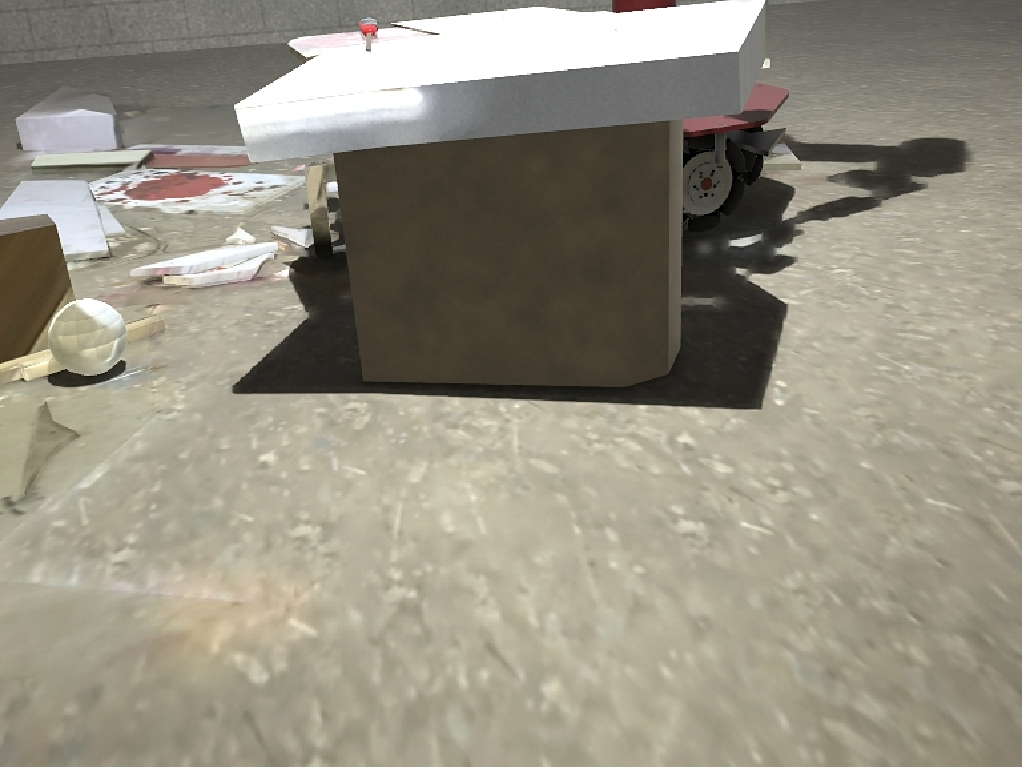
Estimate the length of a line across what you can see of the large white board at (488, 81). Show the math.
True span ≈ 70.2 cm
Endpoints: (234, 107), (767, 53)
Span in the image = √((767 - 234)² + (107 - 53)²) = 536 px
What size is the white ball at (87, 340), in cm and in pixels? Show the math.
True span ≈ 12.2 cm
Endpoints: (87, 298), (87, 375)
Span in the image = 375 - 298 = 77 px
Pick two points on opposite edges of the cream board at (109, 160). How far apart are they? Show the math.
True span ≈ 35.1 cm
Endpoints: (32, 164), (154, 159)
Span in the image = √((154 - 32)² + (164 - 159)²) = 122 px
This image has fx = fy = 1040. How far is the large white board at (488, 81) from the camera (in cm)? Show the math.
Distance = focal length · true span / span in the image = 1040 · 70.2 / 536 = 136.2 cm
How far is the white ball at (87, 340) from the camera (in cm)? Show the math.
Distance = focal length · true span / span in the image = 1040 · 12.2 / 77 = 164.8 cm
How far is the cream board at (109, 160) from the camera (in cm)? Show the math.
Distance = focal length · true span / span in the image = 1040 · 35.1 / 122 = 299.2 cm
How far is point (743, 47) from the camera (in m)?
1.270
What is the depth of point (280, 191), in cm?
267.5
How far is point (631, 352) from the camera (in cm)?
150.4
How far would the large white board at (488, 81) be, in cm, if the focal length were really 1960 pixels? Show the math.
Distance = focal length · true span / span in the image = 1960 · 70.2 / 536 = 256.7 cm
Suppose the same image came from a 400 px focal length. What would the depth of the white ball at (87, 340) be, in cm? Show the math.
Distance = focal length · true span / span in the image = 400 · 12.2 / 77 = 63.4 cm
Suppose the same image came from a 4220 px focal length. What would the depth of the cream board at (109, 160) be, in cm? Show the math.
Distance = focal length · true span / span in the image = 4220 · 35.1 / 122 = 1214.1 cm
